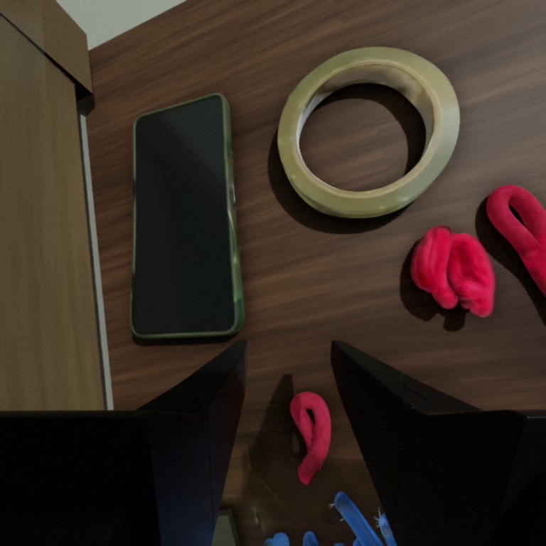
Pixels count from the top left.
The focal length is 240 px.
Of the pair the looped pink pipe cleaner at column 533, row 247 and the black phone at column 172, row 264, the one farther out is the black phone.
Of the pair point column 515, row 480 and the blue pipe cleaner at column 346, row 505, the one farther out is the blue pipe cleaner at column 346, row 505.
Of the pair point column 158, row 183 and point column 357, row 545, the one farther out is point column 158, row 183.
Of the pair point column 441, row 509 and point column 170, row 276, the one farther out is point column 170, row 276.
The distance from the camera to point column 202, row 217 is sixteen centimetres.
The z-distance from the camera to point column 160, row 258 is sixteen centimetres.
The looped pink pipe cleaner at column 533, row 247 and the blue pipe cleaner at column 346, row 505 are sixteen centimetres apart.
